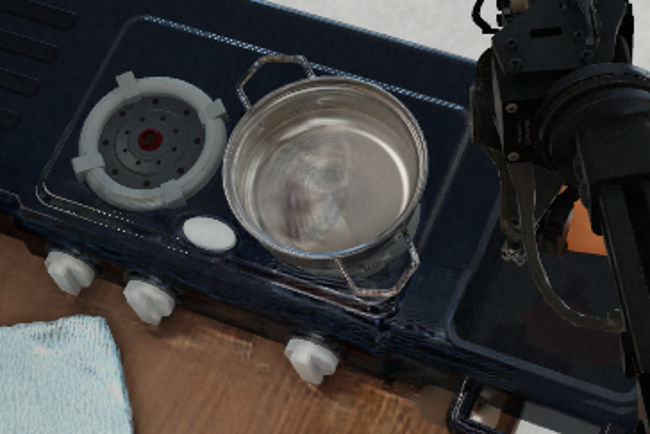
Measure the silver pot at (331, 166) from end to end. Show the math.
True size ≈ 10.0 cm
Edge pixels: (230, 137), (414, 208)
Size in pixels = sqrt((414 - 230)^2 + (208 - 137)^2) = 197 px
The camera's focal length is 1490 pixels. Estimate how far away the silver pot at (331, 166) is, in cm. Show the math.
Distance from the camera = focal length * true size / size in pixels = 1490 * 10.0 / 197 = 75.6 cm
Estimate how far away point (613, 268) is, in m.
0.463
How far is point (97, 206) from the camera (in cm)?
78.7
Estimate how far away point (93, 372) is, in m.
0.784
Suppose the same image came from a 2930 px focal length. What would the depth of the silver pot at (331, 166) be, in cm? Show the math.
Distance from the camera = focal length * true size / size in pixels = 2930 * 10.0 / 197 = 148.7 cm
